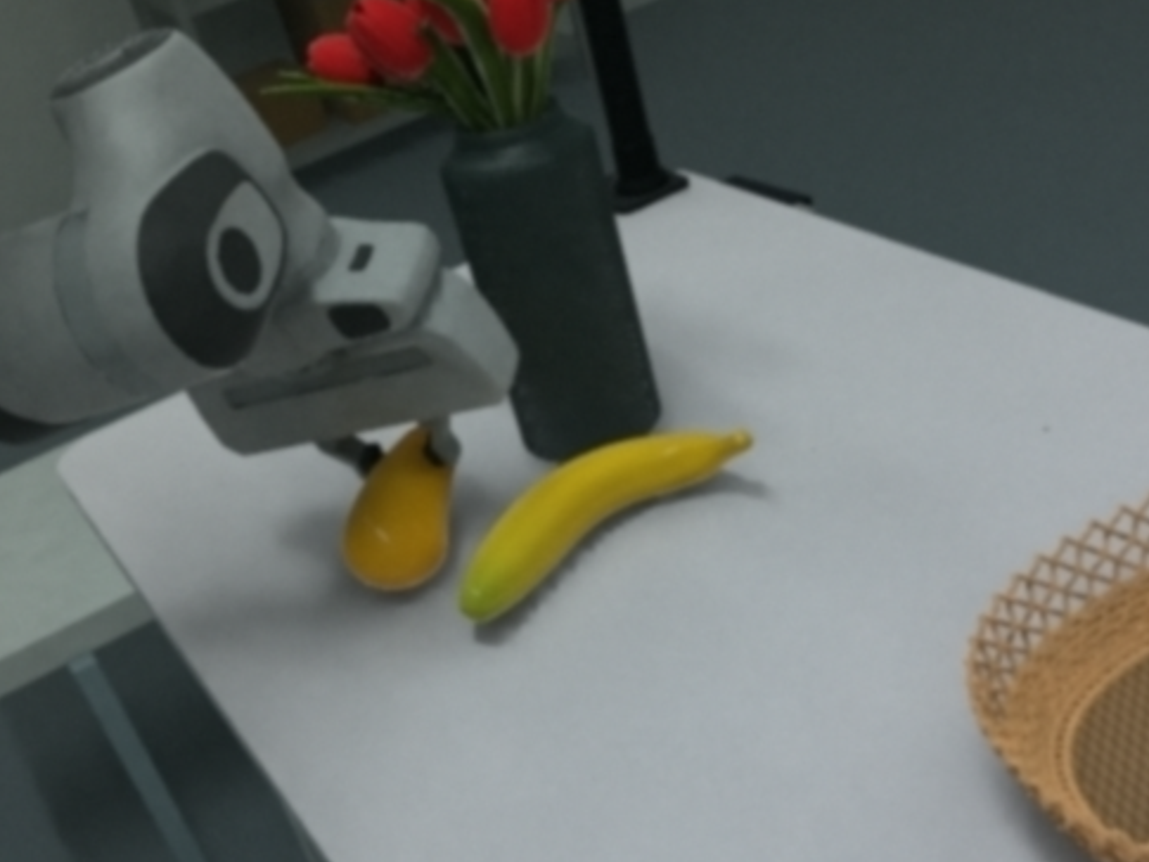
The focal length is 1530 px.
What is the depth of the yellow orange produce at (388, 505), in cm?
90.2
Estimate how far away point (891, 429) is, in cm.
91.6
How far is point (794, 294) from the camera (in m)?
1.093
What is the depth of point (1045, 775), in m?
0.644
